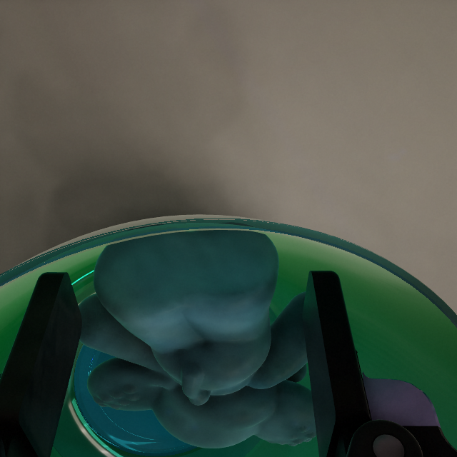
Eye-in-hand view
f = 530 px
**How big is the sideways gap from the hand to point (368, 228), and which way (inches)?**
right by 2.4 in

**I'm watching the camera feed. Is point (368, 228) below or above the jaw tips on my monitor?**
above

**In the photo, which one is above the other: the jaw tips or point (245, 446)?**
the jaw tips

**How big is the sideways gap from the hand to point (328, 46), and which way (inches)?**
right by 1.6 in

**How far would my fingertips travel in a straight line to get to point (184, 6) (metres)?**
0.087 m

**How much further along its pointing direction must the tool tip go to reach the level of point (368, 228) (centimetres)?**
5.4 cm

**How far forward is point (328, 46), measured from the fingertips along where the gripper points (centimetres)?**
7.9 cm

